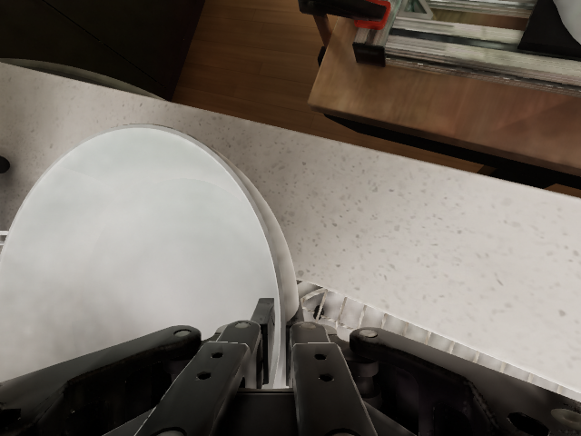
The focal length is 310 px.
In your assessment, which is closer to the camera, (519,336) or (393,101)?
(519,336)

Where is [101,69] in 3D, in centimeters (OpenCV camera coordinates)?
(-64.3, -50.4, 105.1)

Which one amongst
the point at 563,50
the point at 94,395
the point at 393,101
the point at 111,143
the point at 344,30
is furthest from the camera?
the point at 344,30

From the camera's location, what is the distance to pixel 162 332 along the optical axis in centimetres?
9.5

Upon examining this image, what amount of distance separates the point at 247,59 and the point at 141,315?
135.3 cm

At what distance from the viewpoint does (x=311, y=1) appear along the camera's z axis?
1.165 feet

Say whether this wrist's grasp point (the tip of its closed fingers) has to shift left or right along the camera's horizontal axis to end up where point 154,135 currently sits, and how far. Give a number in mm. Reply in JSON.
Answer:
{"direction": "left", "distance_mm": 64}

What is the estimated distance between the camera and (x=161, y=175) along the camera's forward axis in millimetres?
193

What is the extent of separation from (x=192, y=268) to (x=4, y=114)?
1.084ft

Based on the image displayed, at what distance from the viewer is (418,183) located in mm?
196

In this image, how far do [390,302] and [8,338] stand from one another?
228 millimetres

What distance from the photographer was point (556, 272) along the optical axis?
0.169m

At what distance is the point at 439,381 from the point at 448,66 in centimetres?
37.3

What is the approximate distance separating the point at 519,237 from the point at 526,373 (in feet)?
0.942

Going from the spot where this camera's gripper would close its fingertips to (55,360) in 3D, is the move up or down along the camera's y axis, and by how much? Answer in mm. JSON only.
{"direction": "down", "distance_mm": 40}

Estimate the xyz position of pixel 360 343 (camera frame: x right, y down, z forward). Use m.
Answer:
(0.021, 0.037, 0.091)

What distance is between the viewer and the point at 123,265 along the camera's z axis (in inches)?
8.46

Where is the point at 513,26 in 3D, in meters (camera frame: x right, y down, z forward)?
(0.247, -0.212, 0.343)

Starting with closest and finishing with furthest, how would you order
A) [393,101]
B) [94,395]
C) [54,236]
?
1. [94,395]
2. [54,236]
3. [393,101]

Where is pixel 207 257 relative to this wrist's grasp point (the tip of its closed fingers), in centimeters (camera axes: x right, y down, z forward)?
(-4.7, -2.3, 4.9)

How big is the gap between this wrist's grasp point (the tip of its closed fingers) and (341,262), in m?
0.075

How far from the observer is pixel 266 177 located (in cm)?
23.2

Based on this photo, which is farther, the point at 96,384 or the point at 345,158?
the point at 345,158

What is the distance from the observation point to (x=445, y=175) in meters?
0.192

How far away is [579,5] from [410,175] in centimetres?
24.6

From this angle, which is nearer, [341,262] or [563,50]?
[341,262]

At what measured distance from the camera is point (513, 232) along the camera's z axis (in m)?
0.177
